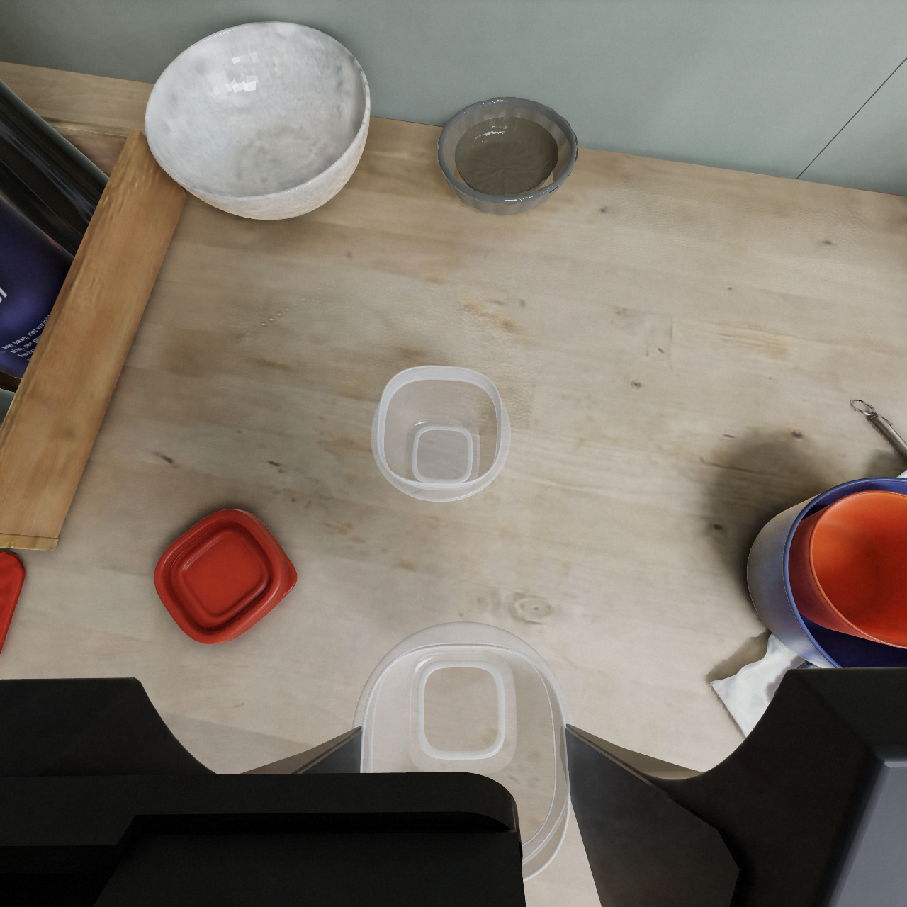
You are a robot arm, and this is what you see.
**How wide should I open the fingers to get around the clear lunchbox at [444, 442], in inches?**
approximately 2.9 inches

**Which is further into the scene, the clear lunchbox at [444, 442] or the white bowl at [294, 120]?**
the white bowl

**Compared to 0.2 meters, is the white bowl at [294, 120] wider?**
no

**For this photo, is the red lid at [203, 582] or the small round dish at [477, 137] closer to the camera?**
the red lid

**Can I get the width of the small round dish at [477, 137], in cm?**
approximately 9.8 centimeters

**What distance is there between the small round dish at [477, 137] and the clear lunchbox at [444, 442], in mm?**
approximately 237 millimeters

